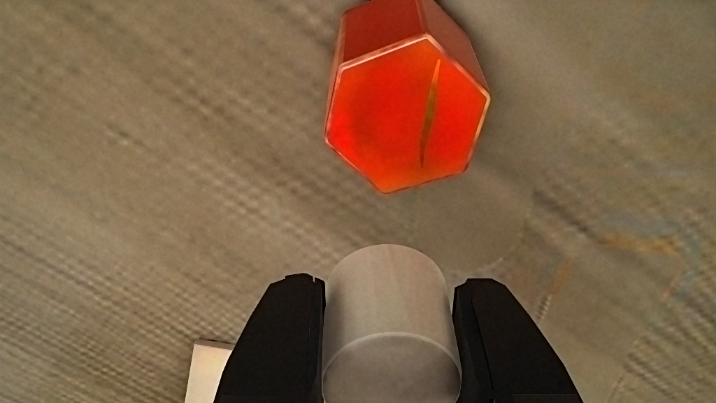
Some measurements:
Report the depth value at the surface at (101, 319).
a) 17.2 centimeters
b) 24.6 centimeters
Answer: b) 24.6 centimeters
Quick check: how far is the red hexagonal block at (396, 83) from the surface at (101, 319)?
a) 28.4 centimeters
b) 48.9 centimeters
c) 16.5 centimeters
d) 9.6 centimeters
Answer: c) 16.5 centimeters
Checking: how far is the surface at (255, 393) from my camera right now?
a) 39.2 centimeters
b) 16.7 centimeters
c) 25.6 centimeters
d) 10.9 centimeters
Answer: d) 10.9 centimeters
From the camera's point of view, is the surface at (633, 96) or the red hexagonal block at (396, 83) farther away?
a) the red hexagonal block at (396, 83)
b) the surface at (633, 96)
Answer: b) the surface at (633, 96)
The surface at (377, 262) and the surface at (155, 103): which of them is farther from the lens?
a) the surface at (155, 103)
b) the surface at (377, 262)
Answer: a) the surface at (155, 103)
